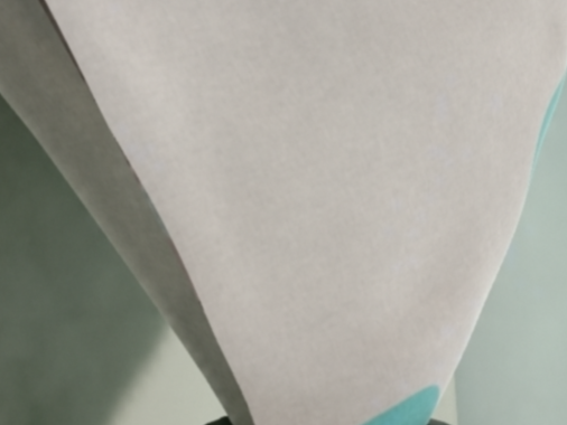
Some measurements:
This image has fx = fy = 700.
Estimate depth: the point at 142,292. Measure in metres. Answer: 0.283 m
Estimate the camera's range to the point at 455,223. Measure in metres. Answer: 0.158 m
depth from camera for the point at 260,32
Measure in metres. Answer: 0.136 m
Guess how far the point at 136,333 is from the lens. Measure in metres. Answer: 0.276 m
